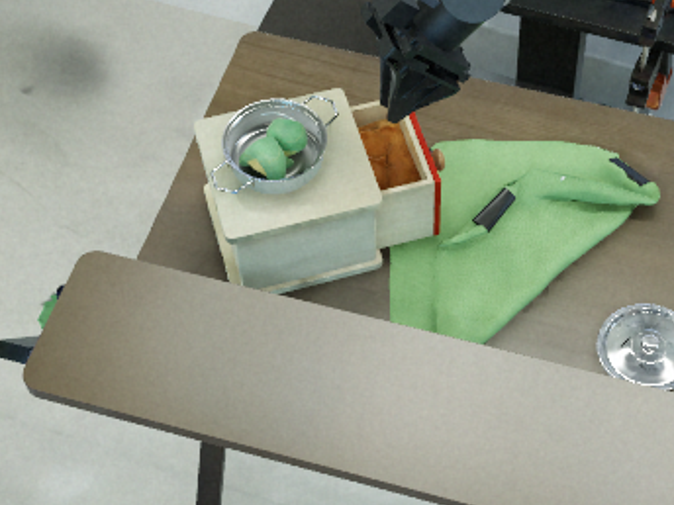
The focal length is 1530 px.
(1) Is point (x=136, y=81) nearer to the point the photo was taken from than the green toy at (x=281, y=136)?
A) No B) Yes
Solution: A) No
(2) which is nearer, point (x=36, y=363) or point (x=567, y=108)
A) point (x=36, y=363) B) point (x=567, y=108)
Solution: A) point (x=36, y=363)
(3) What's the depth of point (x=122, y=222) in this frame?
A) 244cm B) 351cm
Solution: A) 244cm
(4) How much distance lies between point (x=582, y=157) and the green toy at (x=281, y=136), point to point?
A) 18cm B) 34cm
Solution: B) 34cm
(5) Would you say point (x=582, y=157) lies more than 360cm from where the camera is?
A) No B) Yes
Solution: A) No
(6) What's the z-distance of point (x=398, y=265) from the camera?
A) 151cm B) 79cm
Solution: A) 151cm
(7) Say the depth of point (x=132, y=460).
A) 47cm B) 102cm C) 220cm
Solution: C) 220cm
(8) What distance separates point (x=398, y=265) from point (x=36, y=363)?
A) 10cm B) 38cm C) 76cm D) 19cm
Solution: B) 38cm
